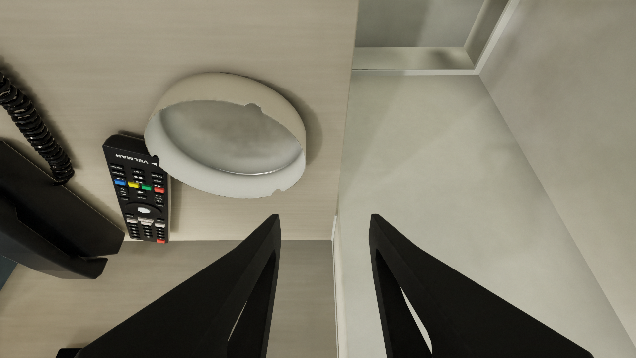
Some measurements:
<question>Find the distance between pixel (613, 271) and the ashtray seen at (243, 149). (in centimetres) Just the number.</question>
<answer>39.4</answer>
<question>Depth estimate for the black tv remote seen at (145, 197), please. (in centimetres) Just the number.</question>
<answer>26.2</answer>
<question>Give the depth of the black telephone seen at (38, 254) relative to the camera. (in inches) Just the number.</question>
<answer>10.4</answer>
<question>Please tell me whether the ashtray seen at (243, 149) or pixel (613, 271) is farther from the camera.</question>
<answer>pixel (613, 271)</answer>
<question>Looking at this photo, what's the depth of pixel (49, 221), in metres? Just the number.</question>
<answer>0.262</answer>
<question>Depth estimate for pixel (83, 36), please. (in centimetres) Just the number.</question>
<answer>15.2</answer>
